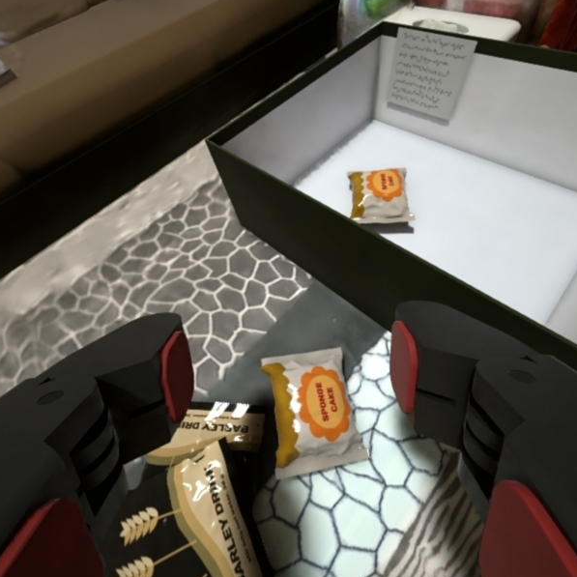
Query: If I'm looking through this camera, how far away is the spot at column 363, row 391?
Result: It's 243 millimeters away.
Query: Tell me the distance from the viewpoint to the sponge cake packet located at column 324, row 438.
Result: Maybe 196 millimeters.
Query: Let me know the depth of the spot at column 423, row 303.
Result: Maybe 131 millimeters.
